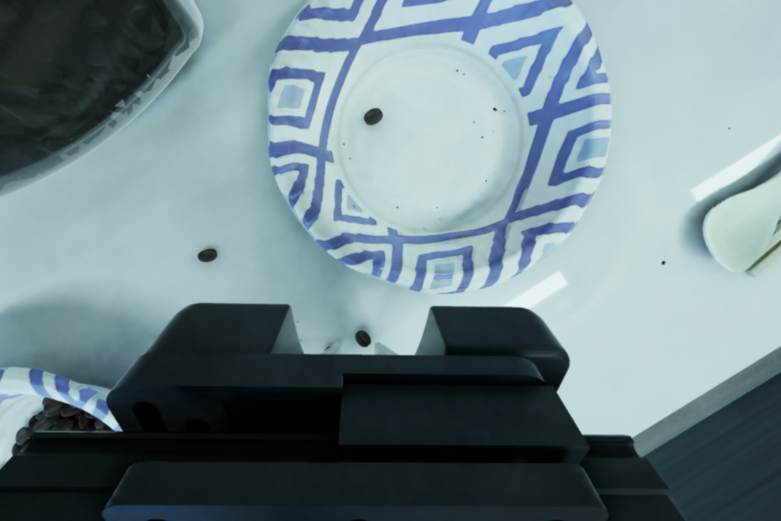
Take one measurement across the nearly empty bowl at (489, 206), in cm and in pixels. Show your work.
Real size ≈ 14.7 cm
Opposite edges: (268, 117), (611, 117)
Size in pixels = 611 - 268 = 343 px
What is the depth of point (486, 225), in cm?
15.1
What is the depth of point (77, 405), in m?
0.127
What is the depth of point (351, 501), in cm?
2.8
